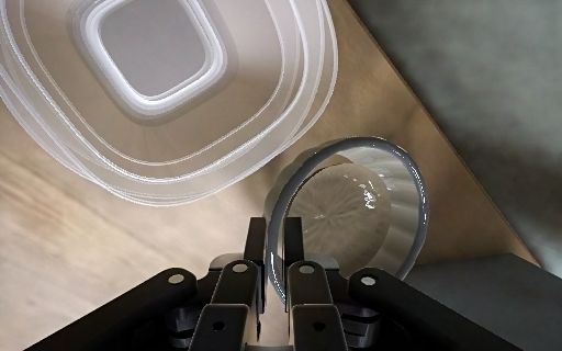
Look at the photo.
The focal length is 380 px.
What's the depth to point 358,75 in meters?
approx. 0.182 m
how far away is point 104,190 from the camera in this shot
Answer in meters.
approx. 0.155 m
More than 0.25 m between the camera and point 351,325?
no
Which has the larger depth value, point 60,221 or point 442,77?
point 442,77
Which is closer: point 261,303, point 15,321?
point 261,303
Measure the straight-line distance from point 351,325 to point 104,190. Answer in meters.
approx. 0.108 m
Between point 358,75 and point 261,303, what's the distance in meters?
approx. 0.113 m
